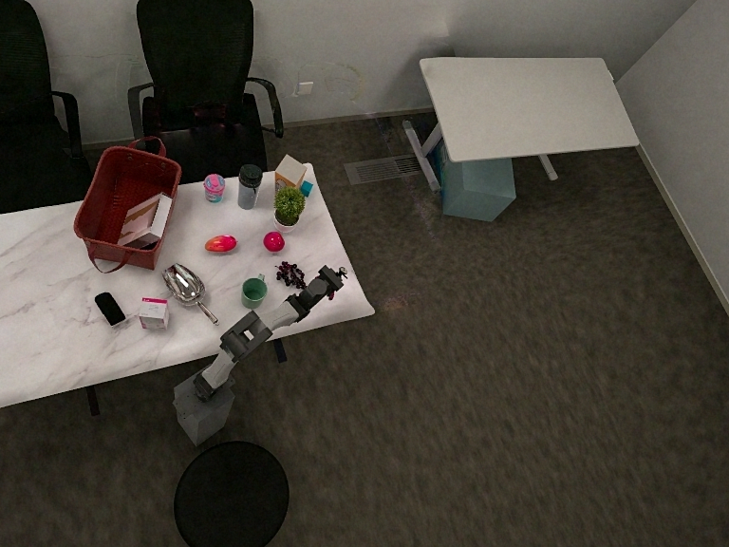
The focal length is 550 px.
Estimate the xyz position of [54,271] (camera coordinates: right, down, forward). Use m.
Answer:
(-1.026, -0.008, 1.897)

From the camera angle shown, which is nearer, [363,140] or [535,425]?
[535,425]

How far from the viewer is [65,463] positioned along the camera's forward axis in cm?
231.6

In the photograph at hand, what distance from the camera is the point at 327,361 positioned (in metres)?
2.780

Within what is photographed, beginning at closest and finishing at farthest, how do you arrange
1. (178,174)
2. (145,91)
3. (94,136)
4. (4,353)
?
(4,353), (178,174), (145,91), (94,136)

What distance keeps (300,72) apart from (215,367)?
69.32 inches

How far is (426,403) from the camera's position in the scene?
111.66 inches

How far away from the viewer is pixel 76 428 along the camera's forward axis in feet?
7.794

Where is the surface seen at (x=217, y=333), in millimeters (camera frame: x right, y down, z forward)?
(-508, 211, 1962)

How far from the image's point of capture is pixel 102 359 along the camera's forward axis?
1831 millimetres

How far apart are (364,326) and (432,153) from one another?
1262mm

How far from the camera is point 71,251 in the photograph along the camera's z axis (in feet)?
6.356

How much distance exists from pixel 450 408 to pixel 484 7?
6.853 ft

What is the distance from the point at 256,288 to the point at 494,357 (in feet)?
5.124

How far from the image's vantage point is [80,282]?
6.250 feet

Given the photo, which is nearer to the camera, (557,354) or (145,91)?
(145,91)

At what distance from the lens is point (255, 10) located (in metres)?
2.399
